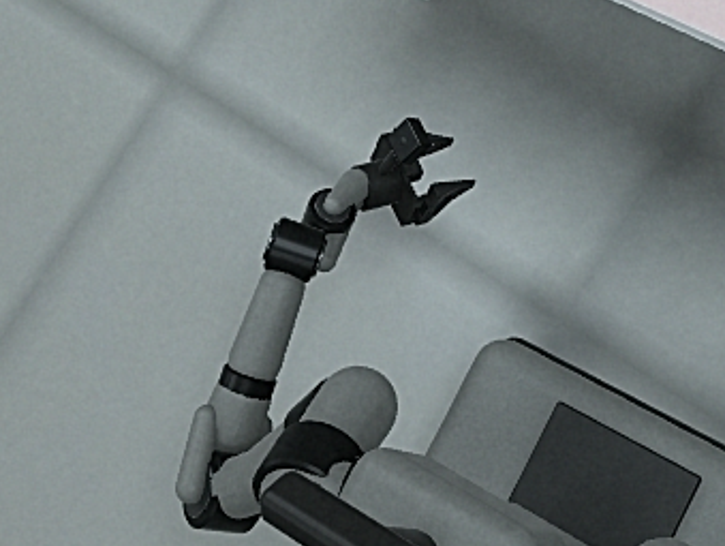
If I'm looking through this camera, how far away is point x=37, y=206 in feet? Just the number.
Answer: 7.6
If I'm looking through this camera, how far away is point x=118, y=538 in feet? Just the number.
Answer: 6.9
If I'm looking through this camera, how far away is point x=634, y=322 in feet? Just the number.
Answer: 6.0
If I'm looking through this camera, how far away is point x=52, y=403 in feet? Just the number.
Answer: 7.3
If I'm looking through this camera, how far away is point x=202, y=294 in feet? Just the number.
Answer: 7.0
